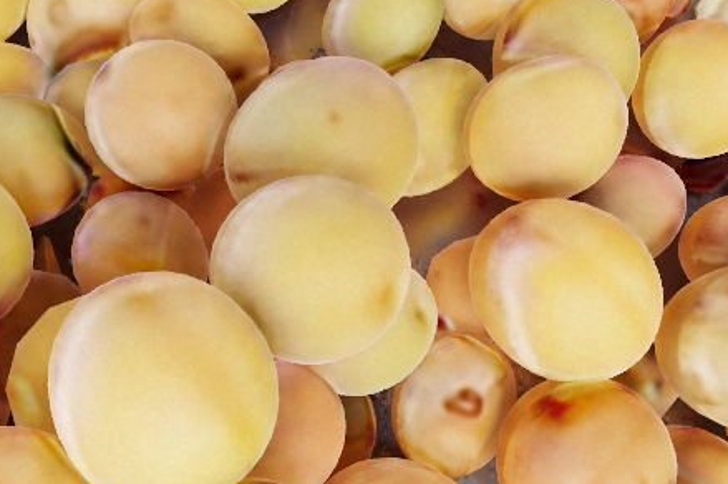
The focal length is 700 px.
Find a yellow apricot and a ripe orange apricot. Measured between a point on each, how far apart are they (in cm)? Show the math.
Yellow apricot: pixel (178, 115), depth ≈ 18.4 cm
Ripe orange apricot: pixel (594, 478), depth ≈ 15.3 cm
Offset across the image ≈ 13.1 cm
Depth offset = 18.4 − 15.3 = 3.1 cm
Total distance = √(offset across the image² + depth offset²) = √(13.1² + 3.1²) = 13.5 cm
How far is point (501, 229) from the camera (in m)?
0.168
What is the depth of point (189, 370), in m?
0.113
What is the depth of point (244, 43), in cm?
22.1
